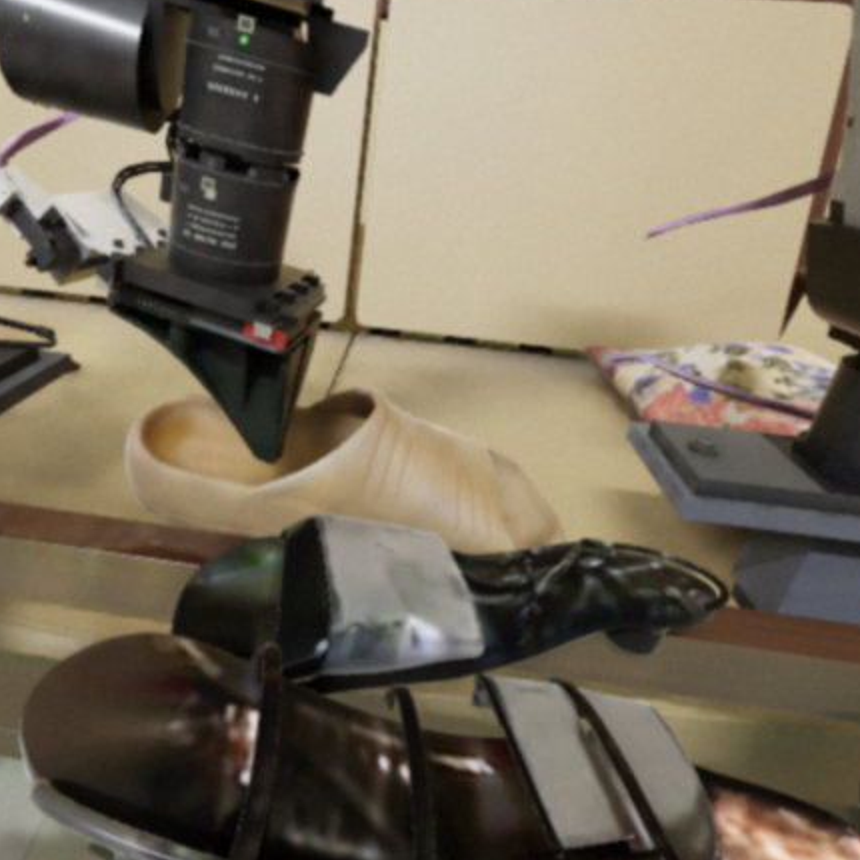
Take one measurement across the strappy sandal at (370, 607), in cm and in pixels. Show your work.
Actual span ≈ 18.3 cm
Opposite edges: (182, 591), (665, 634)
Span in pixels = √((665 − 182)² + (634 − 591)²) = 485 px
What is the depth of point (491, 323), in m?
0.837
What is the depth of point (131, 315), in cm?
30.2
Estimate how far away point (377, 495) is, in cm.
33.5
